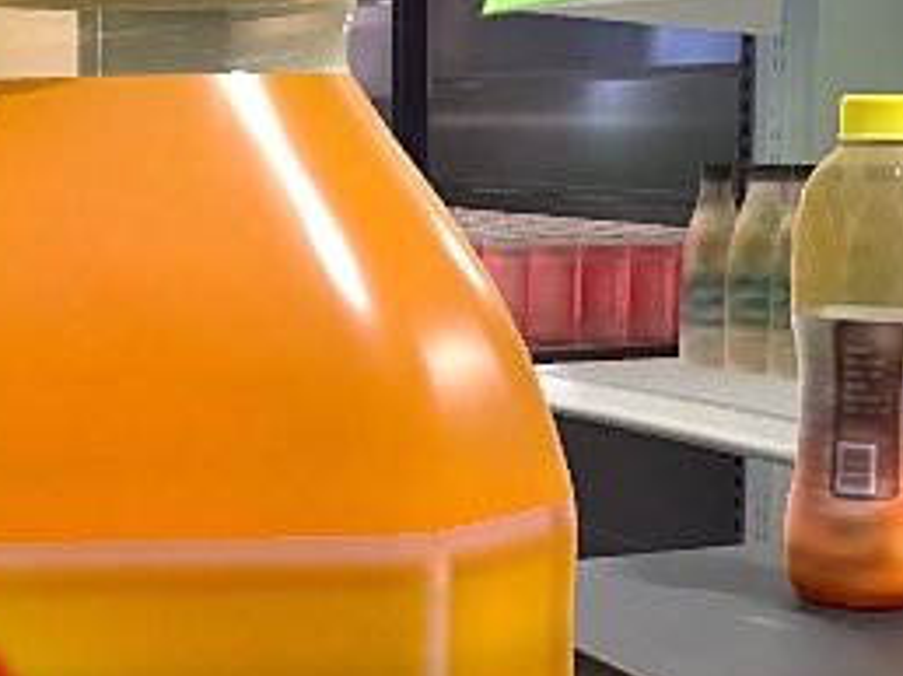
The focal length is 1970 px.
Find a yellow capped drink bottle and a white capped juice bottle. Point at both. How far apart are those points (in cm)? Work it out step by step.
Yellow capped drink bottle: at (866, 390), depth ≈ 82.5 cm
White capped juice bottle: at (180, 323), depth ≈ 13.0 cm
Difference in the image plane ≈ 25.0 cm
Depth difference = 82.5 − 13.0 = 69.5 cm
Distance = √(difference in the image plane² + depth difference²) = √(25.0² + 69.5²) = 73.9 cm
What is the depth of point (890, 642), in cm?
79.4
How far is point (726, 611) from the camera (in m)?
0.847
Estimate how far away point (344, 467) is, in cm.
12.8
